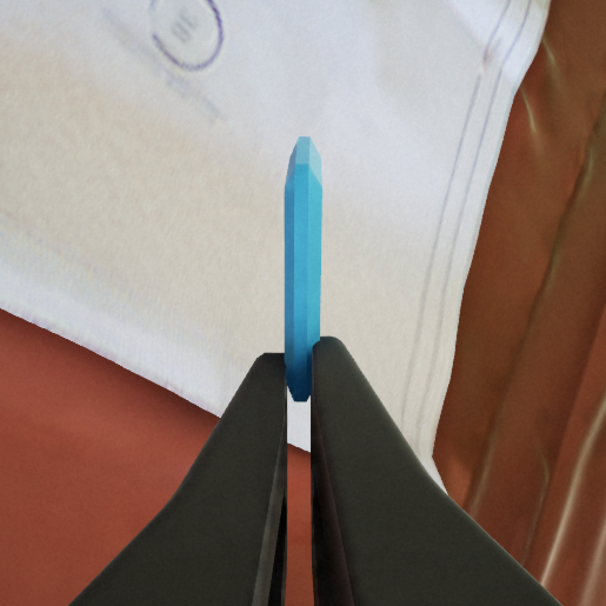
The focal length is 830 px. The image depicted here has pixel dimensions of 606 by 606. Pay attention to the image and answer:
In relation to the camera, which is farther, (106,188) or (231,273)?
(231,273)

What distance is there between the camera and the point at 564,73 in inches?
14.51

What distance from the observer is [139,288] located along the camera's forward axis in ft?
0.713

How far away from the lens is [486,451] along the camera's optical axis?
0.332m

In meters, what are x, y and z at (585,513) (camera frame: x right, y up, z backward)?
(0.129, -0.097, -0.378)

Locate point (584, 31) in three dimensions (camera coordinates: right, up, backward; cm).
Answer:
(12.7, 12.2, -37.9)

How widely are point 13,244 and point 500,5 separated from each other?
8.83 inches

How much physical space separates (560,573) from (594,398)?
0.263 ft

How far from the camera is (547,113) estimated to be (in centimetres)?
36.0

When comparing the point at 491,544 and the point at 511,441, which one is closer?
the point at 491,544

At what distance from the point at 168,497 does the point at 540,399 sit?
19.0 centimetres

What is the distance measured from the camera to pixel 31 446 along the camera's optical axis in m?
0.209

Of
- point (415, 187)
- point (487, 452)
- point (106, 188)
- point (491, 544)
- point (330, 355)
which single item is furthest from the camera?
point (487, 452)

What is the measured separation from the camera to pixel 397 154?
0.971 feet

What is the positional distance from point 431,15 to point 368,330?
11.9cm

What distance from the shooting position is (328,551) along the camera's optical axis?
6.5 centimetres

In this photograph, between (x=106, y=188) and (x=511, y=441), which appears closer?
(x=106, y=188)

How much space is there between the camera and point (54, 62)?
0.694 ft

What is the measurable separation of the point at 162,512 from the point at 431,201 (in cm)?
25.9

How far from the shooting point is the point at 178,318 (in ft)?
0.737

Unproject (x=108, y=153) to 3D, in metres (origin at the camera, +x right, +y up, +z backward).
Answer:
(-0.051, 0.039, -0.220)

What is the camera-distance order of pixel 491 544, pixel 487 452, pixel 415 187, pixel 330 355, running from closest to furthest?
pixel 491 544 → pixel 330 355 → pixel 415 187 → pixel 487 452

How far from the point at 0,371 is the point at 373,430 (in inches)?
6.22
